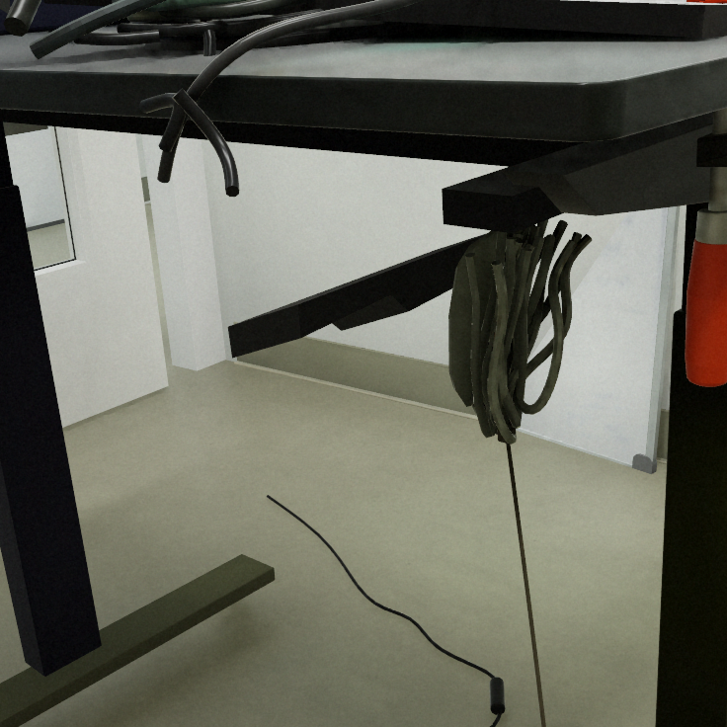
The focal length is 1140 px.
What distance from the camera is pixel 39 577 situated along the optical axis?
1317mm

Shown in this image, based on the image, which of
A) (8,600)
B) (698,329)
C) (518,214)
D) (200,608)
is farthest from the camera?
(8,600)

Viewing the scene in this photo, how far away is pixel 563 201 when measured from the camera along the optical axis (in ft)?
1.538

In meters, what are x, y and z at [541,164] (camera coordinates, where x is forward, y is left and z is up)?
(0.467, -0.073, 0.081)

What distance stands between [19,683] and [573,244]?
3.436 ft

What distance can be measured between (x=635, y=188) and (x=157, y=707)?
1.092m

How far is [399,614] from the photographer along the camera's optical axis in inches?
60.87

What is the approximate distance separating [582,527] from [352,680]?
0.509m

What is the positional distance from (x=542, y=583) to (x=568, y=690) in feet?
0.841

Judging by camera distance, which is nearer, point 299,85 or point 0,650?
point 299,85

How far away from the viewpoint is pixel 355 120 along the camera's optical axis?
0.409 m

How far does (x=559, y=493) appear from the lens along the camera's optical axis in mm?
1874

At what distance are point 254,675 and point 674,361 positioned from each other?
0.933 meters

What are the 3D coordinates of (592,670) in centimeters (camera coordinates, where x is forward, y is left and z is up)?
(140.0, -28.4, -38.0)

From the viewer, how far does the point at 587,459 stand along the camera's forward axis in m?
1.993

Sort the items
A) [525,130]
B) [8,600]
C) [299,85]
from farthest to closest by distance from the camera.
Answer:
[8,600]
[299,85]
[525,130]

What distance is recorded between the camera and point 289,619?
5.117ft

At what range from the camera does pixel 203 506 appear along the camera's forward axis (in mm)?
1918

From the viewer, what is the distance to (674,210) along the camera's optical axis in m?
1.804

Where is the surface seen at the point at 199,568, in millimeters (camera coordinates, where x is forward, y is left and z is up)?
(1715, 248, -309)

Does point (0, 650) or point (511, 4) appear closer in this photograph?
point (511, 4)

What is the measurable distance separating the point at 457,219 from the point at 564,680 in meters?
1.038

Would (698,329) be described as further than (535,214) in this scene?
Yes
